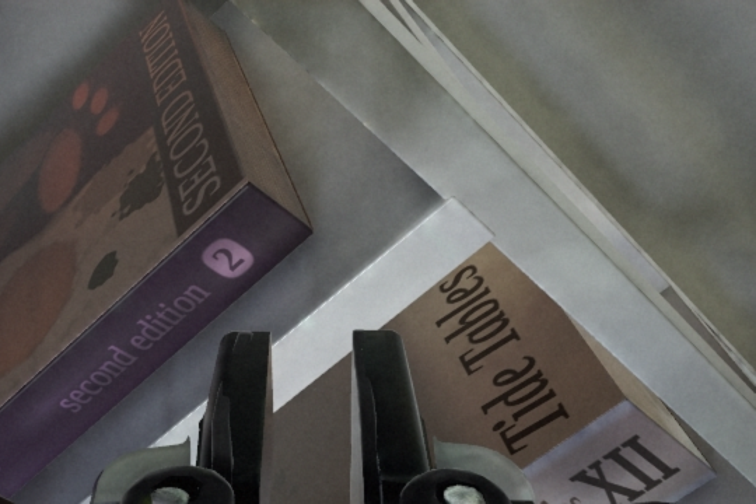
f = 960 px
What is the Euclidean distance from the gripper fingertips to the point at [472, 31]? (Unit: m) A rough figure will do.
0.29 m
Gripper aimed at the point at [248, 275], within 0.01 m? (yes/no)
No
In the direction the gripper is pointing, how far off is the point at [248, 275]? (Unit: m) A rough figure will do.
0.09 m
